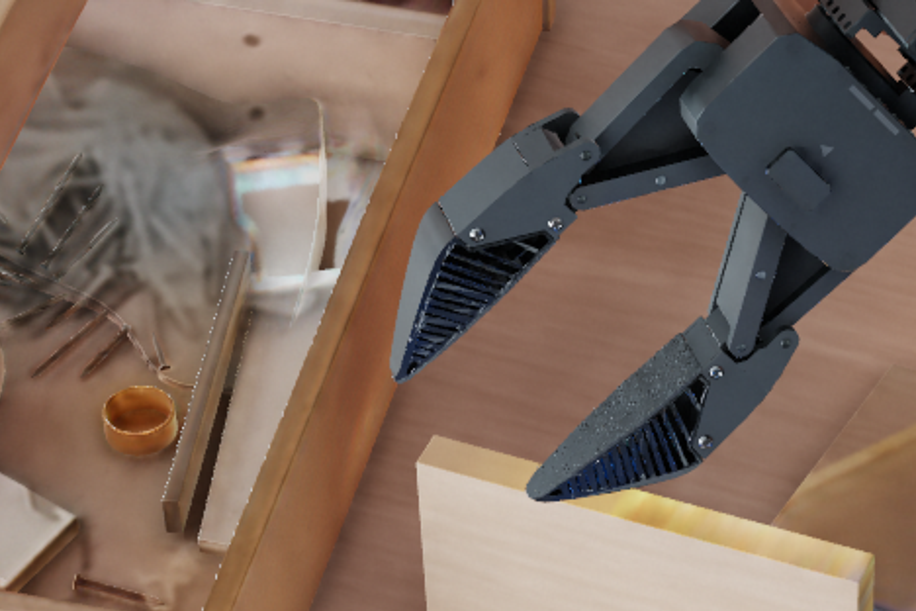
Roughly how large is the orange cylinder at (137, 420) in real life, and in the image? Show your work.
Real span ≈ 2.7 cm
Opposite edges: (104, 425), (175, 415)
Span in pixels = sqrt((175 - 104)^2 + (425 - 415)^2) = 72 px
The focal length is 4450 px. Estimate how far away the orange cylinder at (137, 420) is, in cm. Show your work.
Distance = focal length * real span / span in pixels = 4450 * 2.7 / 72 = 166.9 cm
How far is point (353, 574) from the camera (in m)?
1.67
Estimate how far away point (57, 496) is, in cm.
168.4
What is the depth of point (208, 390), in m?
1.69
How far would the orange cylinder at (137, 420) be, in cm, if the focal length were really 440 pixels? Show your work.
Distance = focal length * real span / span in pixels = 440 * 2.7 / 72 = 16.5 cm
